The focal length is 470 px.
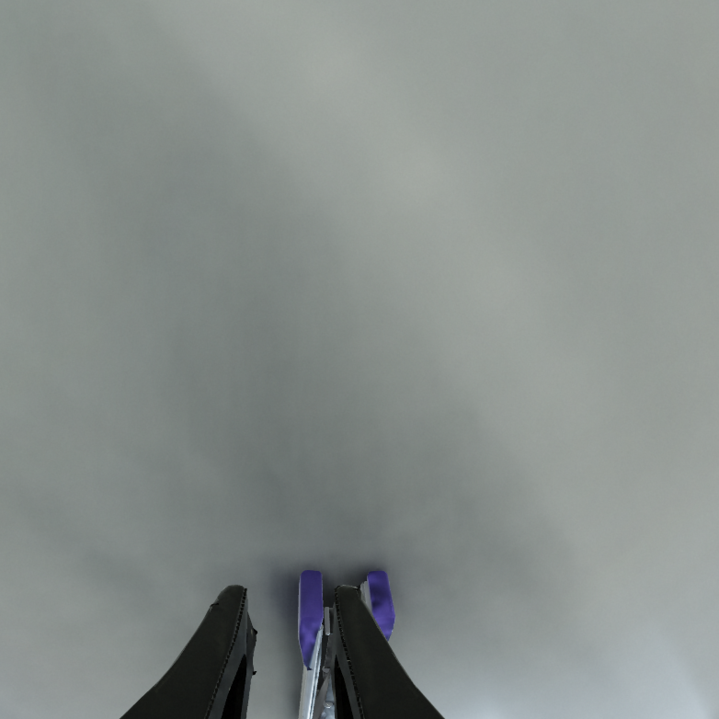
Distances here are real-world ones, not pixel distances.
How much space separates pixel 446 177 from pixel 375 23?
34 mm

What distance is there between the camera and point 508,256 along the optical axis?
9.4cm

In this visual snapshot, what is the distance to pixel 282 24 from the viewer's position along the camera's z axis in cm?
7.3

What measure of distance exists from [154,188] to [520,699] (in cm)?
22.6

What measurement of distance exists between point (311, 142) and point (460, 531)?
10.0 centimetres

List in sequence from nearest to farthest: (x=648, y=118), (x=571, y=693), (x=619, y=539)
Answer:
(x=648, y=118)
(x=619, y=539)
(x=571, y=693)

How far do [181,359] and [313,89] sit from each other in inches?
2.38

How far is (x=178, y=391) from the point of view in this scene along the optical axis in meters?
0.096

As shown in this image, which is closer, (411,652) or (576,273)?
(576,273)

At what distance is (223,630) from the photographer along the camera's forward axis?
7.0cm

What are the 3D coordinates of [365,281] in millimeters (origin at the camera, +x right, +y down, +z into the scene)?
(1, -15, 93)

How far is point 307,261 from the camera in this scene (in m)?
0.090

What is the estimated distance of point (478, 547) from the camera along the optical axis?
0.398 ft

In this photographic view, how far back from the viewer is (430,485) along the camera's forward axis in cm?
11.2

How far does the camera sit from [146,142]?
3.07 inches

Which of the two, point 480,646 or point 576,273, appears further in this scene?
point 480,646

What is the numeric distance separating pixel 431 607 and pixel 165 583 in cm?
7.8

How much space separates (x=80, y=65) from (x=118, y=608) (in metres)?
0.147

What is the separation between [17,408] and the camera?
0.308ft

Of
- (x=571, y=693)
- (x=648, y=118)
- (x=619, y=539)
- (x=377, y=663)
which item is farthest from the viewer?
(x=571, y=693)

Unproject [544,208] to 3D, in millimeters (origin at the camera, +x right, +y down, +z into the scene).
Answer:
(40, -31, 91)

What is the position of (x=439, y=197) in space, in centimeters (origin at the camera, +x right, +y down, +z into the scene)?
(1.6, -3.1, 8.8)
